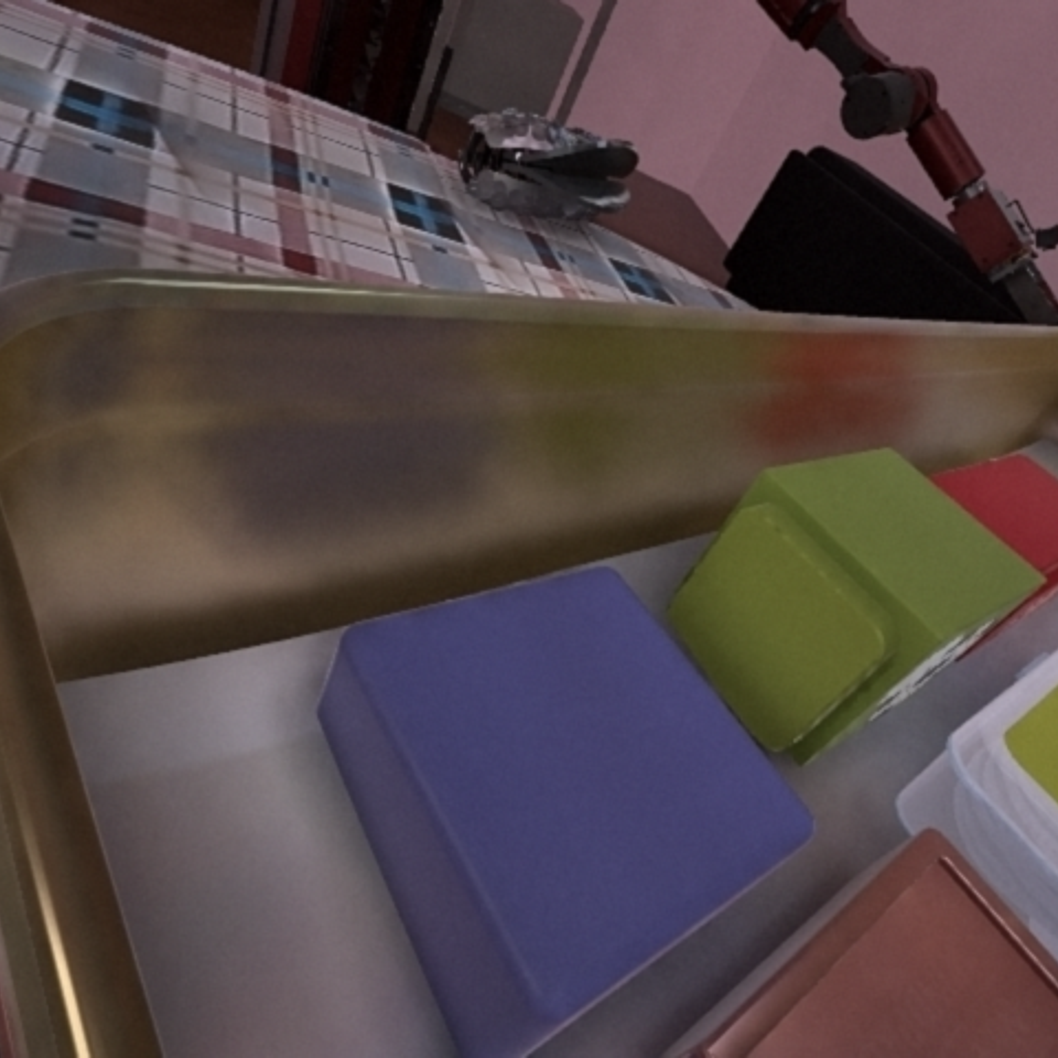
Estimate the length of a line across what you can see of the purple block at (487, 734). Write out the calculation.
Real span ≈ 3.9 cm
Opposite edges: (397, 612), (655, 960)
Span in the image = √((655 − 397)² + (960 − 612)²) = 433 px
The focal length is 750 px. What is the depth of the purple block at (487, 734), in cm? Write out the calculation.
Depth = focal length × real span ÷ span in the image = 750 × 3.9 ÷ 433 = 6.8 cm
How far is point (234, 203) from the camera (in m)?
0.190
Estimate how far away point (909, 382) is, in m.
0.151
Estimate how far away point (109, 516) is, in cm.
6.4
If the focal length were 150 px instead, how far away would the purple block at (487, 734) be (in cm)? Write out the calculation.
Depth = focal length × real span ÷ span in the image = 150 × 3.9 ÷ 433 = 1.4 cm
